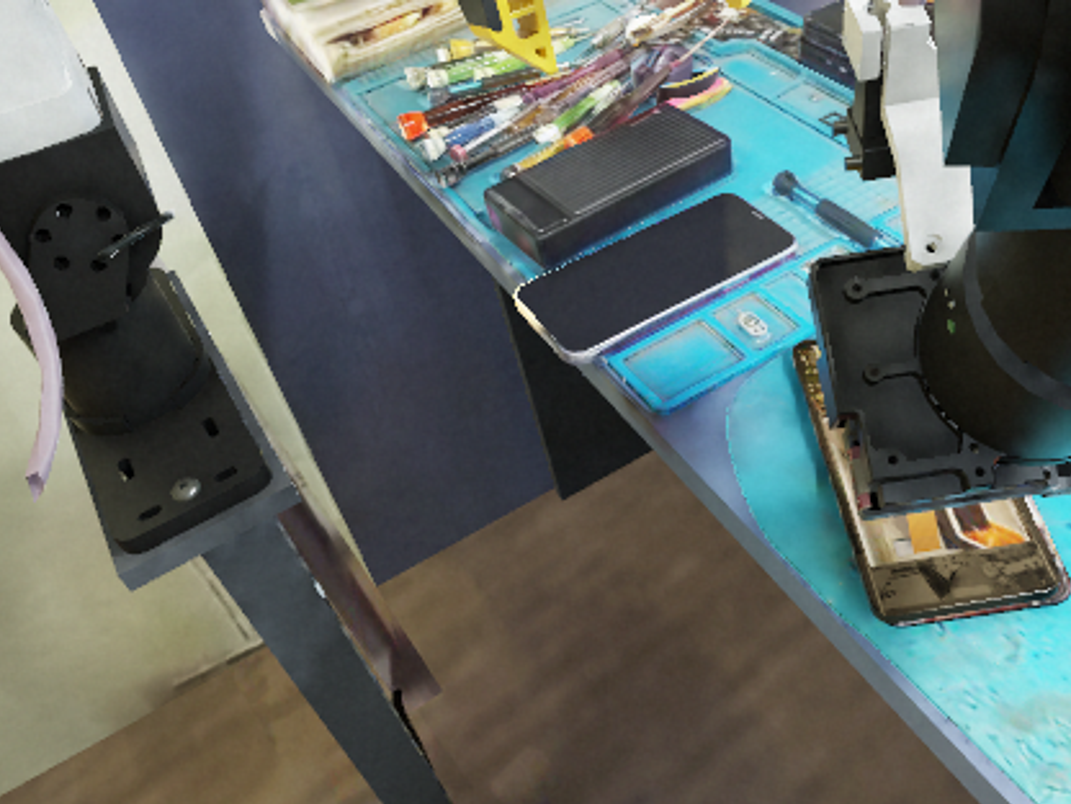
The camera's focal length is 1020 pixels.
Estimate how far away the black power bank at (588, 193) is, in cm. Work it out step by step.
True size ~ 13.8 cm
Edge pixels: (504, 236), (717, 129)
Size in the image = sqrt((717 - 504)**2 + (236 - 129)**2) = 238 px
Distance = focal length * true size / size in the image = 1020 * 13.8 / 238 = 59.1 cm
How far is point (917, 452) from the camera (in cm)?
25.5
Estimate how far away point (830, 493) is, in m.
0.426
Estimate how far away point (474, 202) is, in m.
0.619
